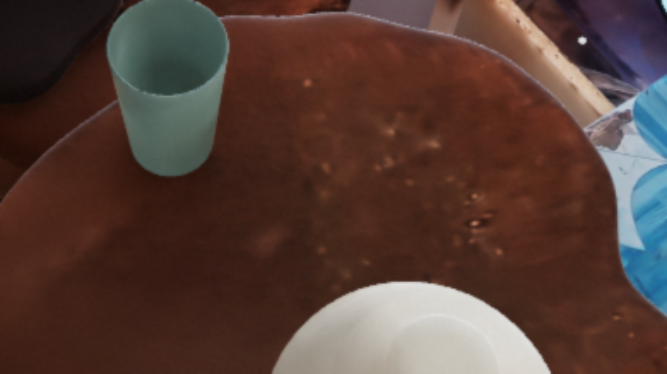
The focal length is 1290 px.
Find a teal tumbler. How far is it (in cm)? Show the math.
Position in the image: (178, 75)
Endpoints: (115, 86), (221, 86)
Size in the image = 221 − 115 = 106 px
Real size ≈ 6.7 cm
Depth = focal length × real size / size in the image = 1290 × 6.7 / 106 = 81.5 cm
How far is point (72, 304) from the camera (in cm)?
84.2
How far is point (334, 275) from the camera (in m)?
0.859
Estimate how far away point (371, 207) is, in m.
0.896
